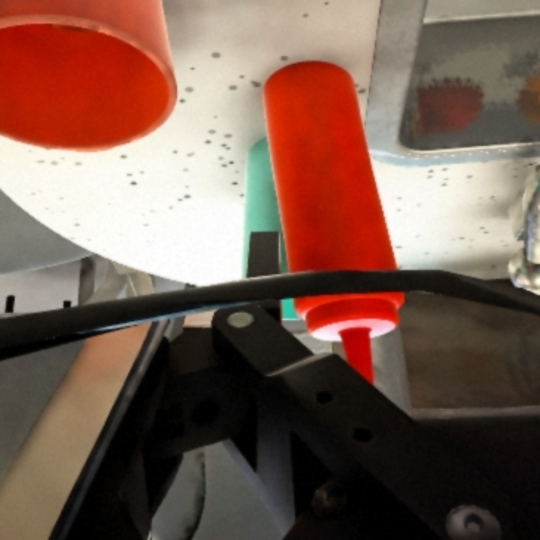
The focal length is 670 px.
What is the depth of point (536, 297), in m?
0.078
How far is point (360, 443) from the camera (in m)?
0.084
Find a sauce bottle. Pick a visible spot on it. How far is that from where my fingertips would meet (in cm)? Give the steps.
Where the fingertips would meet: pixel (410, 239), depth ~ 17.2 cm
Sauce bottle: pixel (320, 211), depth ~ 20.8 cm
Forward = object depth - fingertip depth = 20.8 - 17.2 = 3.6 cm
Right of the fingertips ~ -2.1 cm
Down from the fingertips ~ -0.6 cm
Total distance = sqrt(forward**2 + right**2 + down**2) = sqrt(3.6**2 + (-2.1)**2 + (-0.6)**2) = 4.2 cm
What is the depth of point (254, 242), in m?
0.154
